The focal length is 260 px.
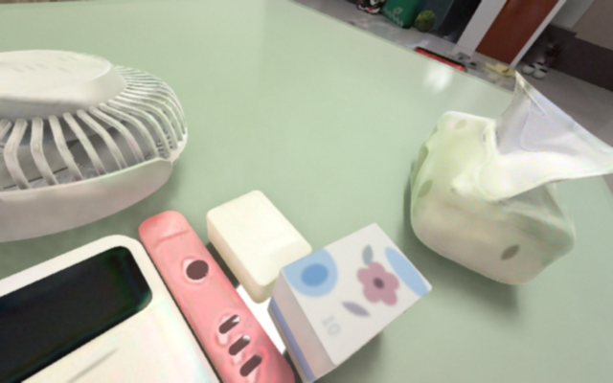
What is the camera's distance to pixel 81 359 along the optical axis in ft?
0.30

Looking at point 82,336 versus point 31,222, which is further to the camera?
point 31,222

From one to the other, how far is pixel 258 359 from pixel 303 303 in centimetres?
4.8

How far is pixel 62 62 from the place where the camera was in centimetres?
15.5

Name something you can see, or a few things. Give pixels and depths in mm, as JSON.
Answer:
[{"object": "pink remote", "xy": [181, 271], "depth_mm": 149}, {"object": "white flower-patterned box", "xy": [331, 308], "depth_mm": 108}, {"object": "cream-white rectangular block", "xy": [257, 259], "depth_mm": 144}]

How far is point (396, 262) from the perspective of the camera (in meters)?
0.13

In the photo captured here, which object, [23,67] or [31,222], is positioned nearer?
[31,222]

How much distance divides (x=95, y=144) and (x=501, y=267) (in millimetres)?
288

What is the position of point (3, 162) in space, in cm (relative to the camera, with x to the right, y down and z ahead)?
(-16.5, -1.6, 13.9)

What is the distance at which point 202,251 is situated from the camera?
0.16 metres

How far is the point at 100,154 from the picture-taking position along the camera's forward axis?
0.515 ft

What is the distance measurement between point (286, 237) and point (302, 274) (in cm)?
4.4

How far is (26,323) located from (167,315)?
0.05m

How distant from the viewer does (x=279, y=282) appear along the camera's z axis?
12.0cm

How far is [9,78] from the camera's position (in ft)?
0.43

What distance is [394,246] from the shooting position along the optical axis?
13.8 centimetres

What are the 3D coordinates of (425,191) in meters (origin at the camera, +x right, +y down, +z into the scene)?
(0.091, 0.000, 0.196)

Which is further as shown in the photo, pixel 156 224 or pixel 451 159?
pixel 451 159
